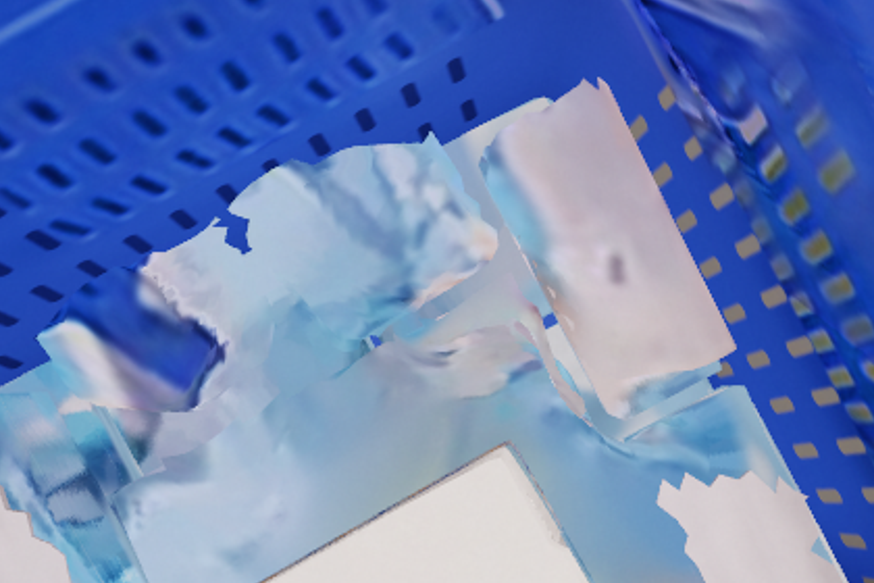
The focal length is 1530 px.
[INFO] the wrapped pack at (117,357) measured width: 9.7 cm
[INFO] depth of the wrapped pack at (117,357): 65.4 cm
